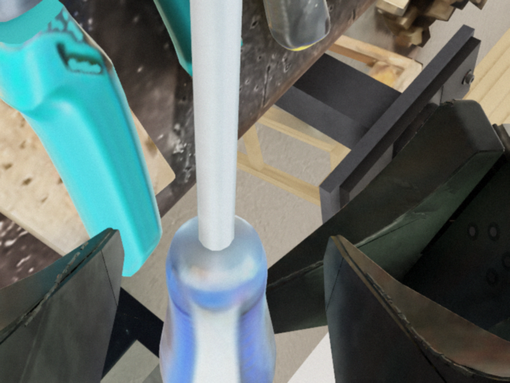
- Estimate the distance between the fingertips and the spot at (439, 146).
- Estimated at 6.6 cm.
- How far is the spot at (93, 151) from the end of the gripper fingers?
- approx 6.3 cm
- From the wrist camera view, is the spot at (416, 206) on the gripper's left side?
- no
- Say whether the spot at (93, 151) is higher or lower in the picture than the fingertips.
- The spot at (93, 151) is higher in the picture.
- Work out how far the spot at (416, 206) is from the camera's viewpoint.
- I'd estimate 17.3 cm.
